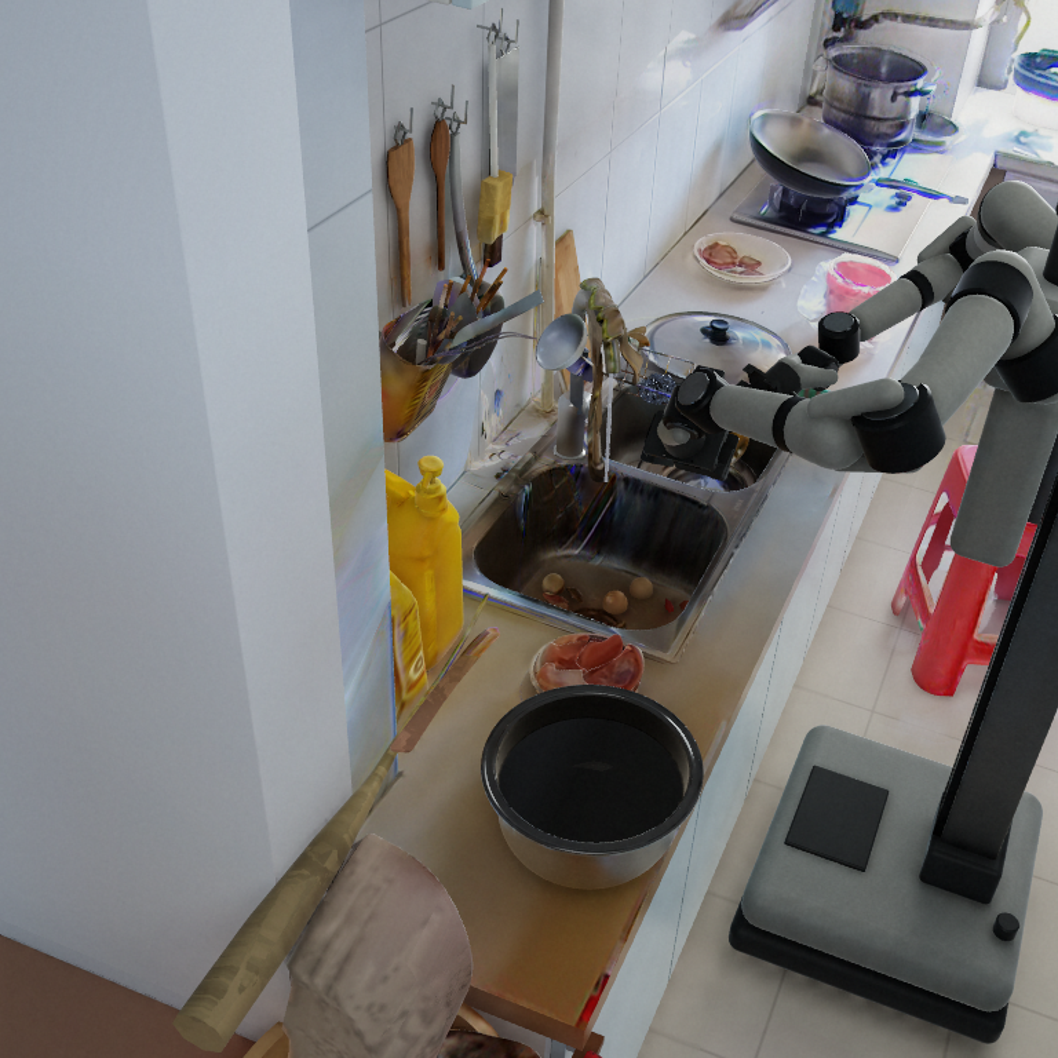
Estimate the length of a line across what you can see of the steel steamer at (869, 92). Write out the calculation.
Actual size ≈ 29.5 cm
Opposite edges: (813, 66), (916, 115)
Size in pixels = sqrt((916 - 813)^2 + (115 - 66)^2) = 114 px
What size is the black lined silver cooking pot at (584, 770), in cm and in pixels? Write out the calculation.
Actual size ≈ 25.4 cm
Opposite edges: (500, 823), (694, 739)
Size in pixels = sqrt((694 - 500)^2 + (823 - 739)^2) = 211 px
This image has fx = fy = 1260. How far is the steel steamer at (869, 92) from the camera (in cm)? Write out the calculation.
Depth = focal length * actual size / size in pixels = 1260 * 29.5 / 114 = 326.1 cm
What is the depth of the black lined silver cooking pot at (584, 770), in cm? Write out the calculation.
Depth = focal length * actual size / size in pixels = 1260 * 25.4 / 211 = 151.7 cm
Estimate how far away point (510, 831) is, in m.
1.418
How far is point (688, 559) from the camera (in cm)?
214.6
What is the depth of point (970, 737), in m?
2.026
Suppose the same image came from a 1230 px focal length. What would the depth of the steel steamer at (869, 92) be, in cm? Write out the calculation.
Depth = focal length * actual size / size in pixels = 1230 * 29.5 / 114 = 318.3 cm
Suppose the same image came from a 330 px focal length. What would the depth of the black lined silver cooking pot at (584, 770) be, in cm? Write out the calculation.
Depth = focal length * actual size / size in pixels = 330 * 25.4 / 211 = 39.7 cm
